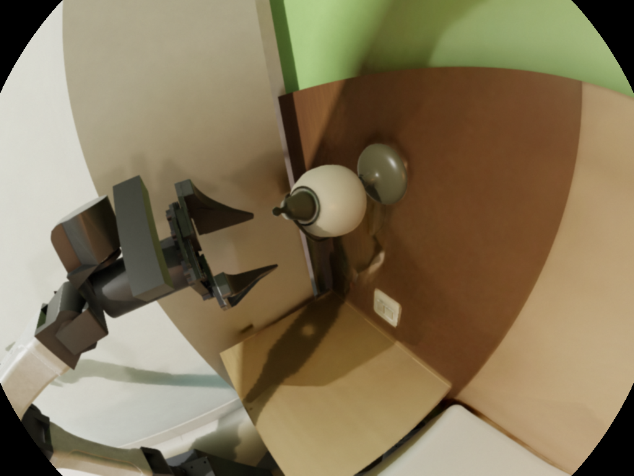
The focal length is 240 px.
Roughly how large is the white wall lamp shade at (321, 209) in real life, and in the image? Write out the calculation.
Real size ≈ 11.3 cm
Edges: (302, 232), (354, 173)
Size in the image = √((354 - 302)² + (232 - 173)²) = 79 px
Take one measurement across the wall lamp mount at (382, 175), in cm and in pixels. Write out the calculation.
Real size ≈ 10.3 cm
Edges: (368, 146), (396, 202)
Size in the image = √((396 - 368)² + (202 - 146)²) = 63 px
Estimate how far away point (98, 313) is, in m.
0.161
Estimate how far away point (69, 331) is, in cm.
12.4
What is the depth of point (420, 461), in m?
0.303
